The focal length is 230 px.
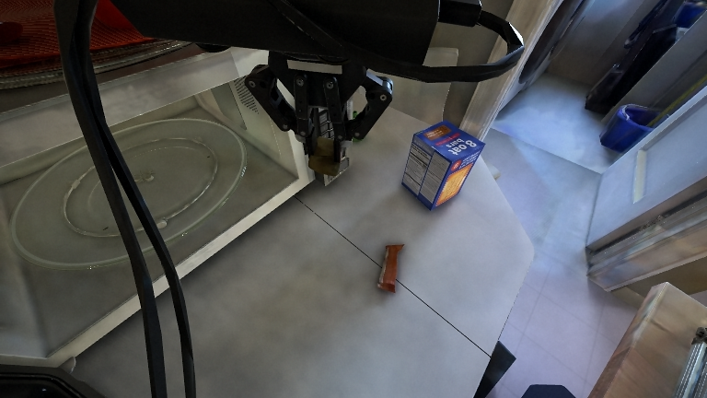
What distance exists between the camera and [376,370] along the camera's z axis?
0.319 m

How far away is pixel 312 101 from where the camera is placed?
216 mm

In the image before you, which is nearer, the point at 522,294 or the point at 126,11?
the point at 126,11

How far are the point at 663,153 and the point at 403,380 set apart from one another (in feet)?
5.636

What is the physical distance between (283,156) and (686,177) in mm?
1484

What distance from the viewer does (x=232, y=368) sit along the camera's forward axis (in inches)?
12.54

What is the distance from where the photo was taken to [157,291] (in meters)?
0.348

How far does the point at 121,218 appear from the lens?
0.094 metres

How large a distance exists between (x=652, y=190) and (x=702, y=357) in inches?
45.64

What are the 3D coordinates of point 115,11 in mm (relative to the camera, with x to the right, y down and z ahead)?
(-229, -181, 224)

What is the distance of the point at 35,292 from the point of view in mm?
326

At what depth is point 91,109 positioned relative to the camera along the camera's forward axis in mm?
89

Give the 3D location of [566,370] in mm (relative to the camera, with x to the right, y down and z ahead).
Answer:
(834, 672, 909)

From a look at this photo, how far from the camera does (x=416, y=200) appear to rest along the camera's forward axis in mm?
510

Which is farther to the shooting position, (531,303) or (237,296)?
(531,303)

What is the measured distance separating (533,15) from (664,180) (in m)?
0.964

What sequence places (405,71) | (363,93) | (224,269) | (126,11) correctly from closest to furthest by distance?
(405,71)
(126,11)
(224,269)
(363,93)

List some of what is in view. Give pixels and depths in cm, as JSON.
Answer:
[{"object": "woven place mat", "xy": [96, 64], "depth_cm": 20.7}, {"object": "olive-brown block", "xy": [318, 165], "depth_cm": 26.8}, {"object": "blue snack box", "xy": [446, 155], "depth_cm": 39.6}, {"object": "orange sachet", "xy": [383, 282], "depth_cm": 38.2}]
